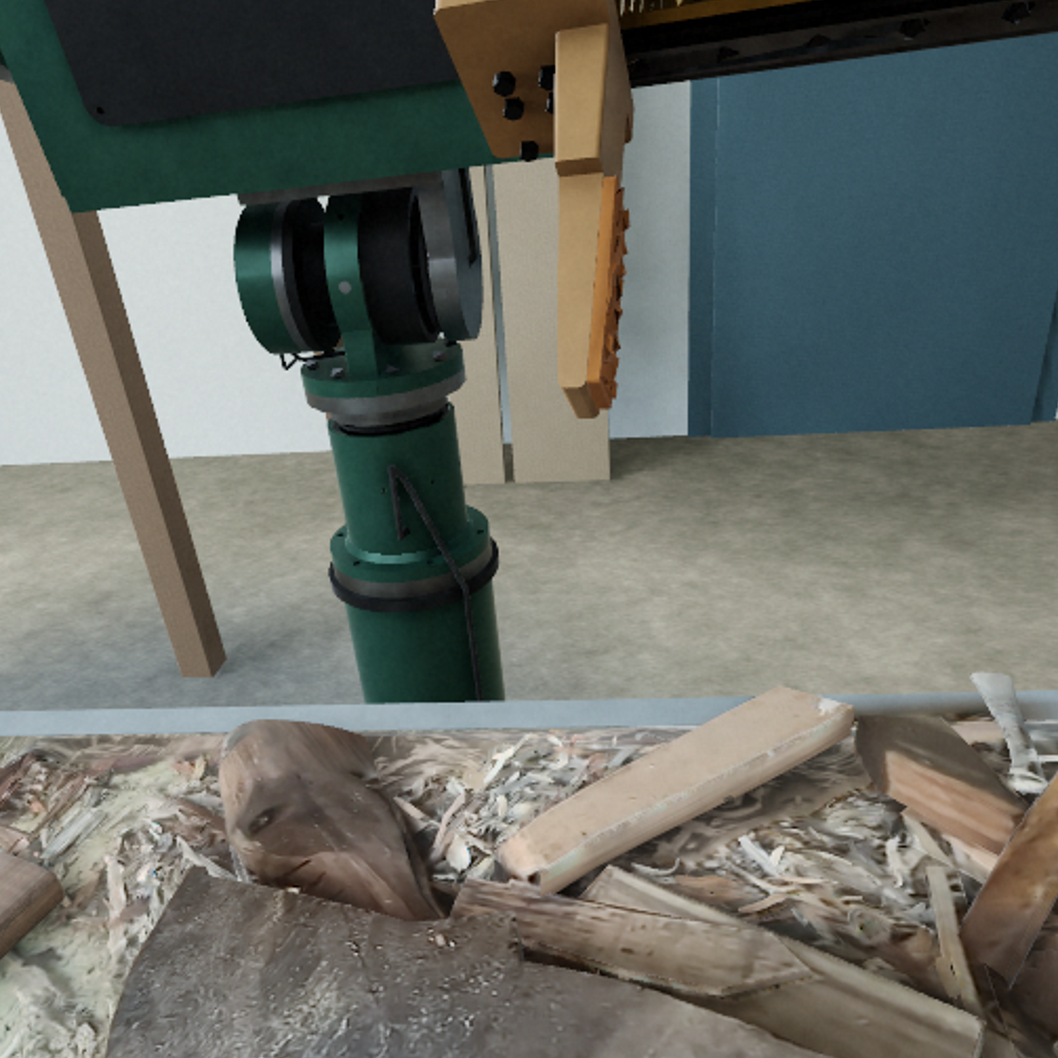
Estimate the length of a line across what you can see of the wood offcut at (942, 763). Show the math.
Real size ≈ 3.4 cm
Edge pixels: (917, 809), (958, 736)
Apparent size = sqrt((958 - 917)^2 + (809 - 736)^2) = 84 px
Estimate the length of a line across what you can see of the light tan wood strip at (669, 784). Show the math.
Real size ≈ 3.1 cm
Edge pixels: (652, 751), (688, 820)
Apparent size = sqrt((688 - 652)^2 + (820 - 751)^2) = 78 px
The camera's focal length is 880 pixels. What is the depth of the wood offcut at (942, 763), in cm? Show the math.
Distance = focal length * real size / apparent size = 880 * 3.4 / 84 = 35.6 cm
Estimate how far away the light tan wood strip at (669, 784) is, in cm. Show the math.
Distance = focal length * real size / apparent size = 880 * 3.1 / 78 = 35.0 cm
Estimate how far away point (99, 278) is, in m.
1.518
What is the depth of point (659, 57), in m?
0.159
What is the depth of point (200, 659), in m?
1.871
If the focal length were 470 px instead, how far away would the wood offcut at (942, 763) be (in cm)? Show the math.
Distance = focal length * real size / apparent size = 470 * 3.4 / 84 = 19.0 cm
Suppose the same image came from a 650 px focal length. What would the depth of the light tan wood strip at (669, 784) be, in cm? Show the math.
Distance = focal length * real size / apparent size = 650 * 3.1 / 78 = 25.8 cm
